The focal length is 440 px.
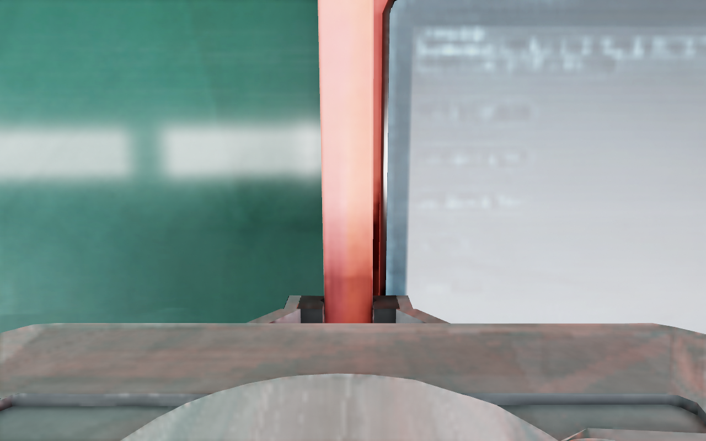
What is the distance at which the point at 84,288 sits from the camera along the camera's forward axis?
10.98 inches

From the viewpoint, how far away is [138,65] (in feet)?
0.830

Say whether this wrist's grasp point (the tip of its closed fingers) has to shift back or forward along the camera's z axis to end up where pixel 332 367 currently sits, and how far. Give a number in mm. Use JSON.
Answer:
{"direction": "back", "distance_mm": 78}

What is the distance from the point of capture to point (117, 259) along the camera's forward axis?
0.903 ft

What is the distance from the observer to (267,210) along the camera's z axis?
0.270 metres

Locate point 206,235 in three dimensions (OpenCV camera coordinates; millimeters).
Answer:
(-91, 9, 273)

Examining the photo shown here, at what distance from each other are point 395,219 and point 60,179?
21.6 centimetres

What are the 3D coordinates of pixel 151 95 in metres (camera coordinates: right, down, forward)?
(-0.117, -0.073, 0.256)

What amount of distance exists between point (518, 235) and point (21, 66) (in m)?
0.285

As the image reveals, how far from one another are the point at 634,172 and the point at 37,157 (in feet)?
1.027

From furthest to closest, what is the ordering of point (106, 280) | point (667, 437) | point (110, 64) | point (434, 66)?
1. point (106, 280)
2. point (110, 64)
3. point (434, 66)
4. point (667, 437)

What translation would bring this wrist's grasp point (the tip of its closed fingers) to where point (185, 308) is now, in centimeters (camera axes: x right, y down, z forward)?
(-10.6, 1.9, 10.1)

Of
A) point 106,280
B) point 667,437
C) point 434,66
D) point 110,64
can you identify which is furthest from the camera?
point 106,280

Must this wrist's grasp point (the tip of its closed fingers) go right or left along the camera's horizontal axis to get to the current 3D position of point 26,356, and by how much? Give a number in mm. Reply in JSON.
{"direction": "left", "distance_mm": 78}

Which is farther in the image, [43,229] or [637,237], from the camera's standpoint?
[43,229]

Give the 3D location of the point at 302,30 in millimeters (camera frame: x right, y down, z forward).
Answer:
(-29, -108, 250)

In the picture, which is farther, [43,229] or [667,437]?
[43,229]

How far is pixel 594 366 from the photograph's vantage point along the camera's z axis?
10.3 centimetres

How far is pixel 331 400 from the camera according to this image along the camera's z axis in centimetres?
4.6

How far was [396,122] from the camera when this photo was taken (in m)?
0.166

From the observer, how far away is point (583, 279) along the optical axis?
0.178 m

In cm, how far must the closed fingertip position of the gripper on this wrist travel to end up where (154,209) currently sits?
15.5

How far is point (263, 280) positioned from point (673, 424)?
227 millimetres

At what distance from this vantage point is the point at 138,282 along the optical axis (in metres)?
0.278

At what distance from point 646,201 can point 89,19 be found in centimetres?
29.5

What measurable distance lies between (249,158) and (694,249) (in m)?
0.224

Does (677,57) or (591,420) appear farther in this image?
(677,57)
